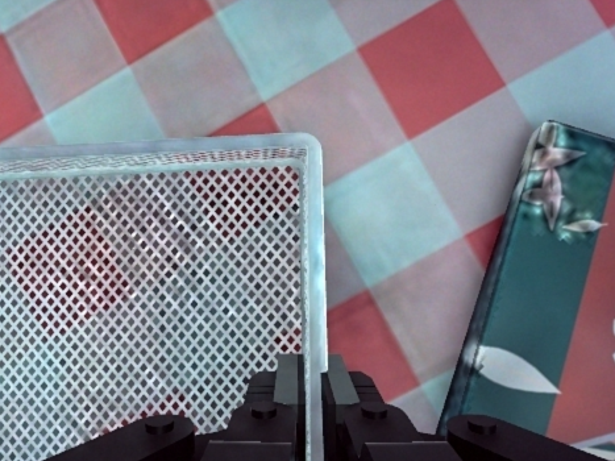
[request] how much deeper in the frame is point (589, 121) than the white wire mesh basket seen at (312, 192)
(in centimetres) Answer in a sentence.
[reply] It's 4.6 cm farther away.
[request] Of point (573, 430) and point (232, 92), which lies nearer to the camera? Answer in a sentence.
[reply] It's point (573, 430).
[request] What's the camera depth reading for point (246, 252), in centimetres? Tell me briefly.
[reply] About 18.7 cm from the camera.
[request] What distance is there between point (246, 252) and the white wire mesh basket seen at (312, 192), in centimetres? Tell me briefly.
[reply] Looks like 5.2 cm.
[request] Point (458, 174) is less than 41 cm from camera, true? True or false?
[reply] True.
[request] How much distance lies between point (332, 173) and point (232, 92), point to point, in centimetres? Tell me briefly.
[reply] Around 5.0 cm.
